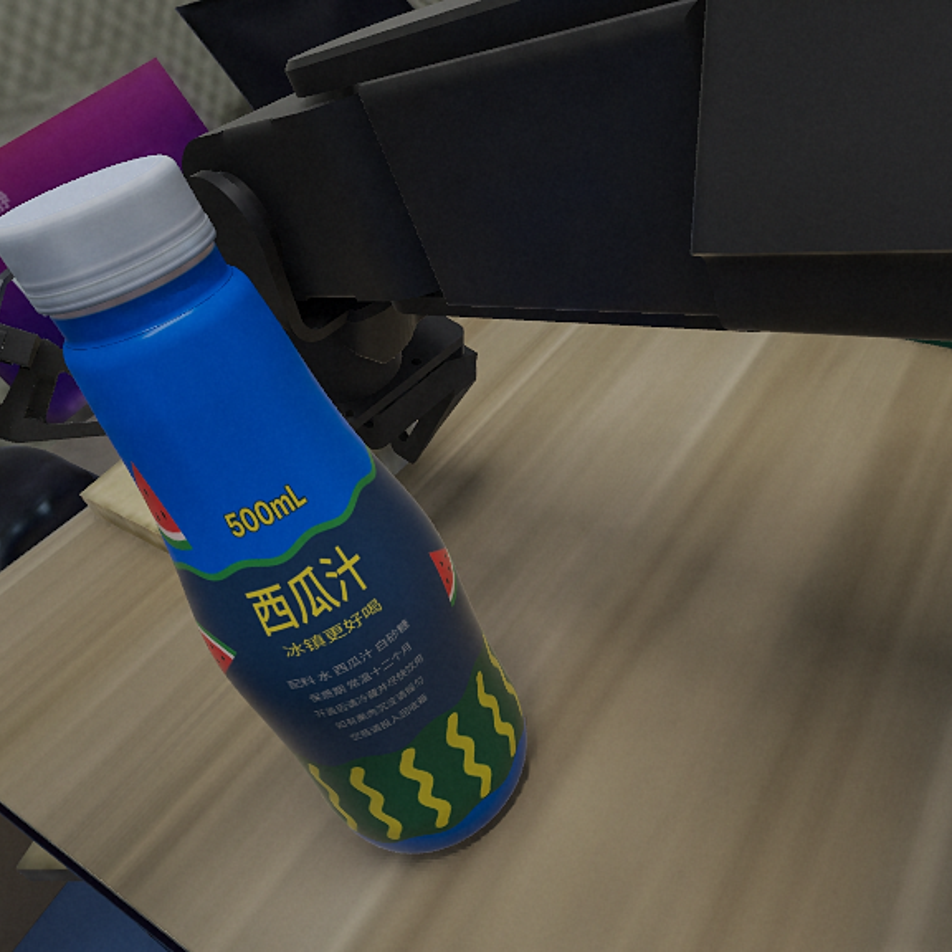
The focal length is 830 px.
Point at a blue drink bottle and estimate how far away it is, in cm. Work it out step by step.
Location: (404, 701)
Edge pixels: (186, 596), (401, 485)
Span in the image = sqrt((401 - 186)**2 + (596 - 485)**2) = 242 px
True span ~ 6.2 cm
Distance from the camera = focal length * true span / span in the image = 830 * 6.2 / 242 = 21.3 cm
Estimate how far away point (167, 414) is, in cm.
18.3
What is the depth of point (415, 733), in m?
0.239
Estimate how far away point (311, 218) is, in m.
0.253
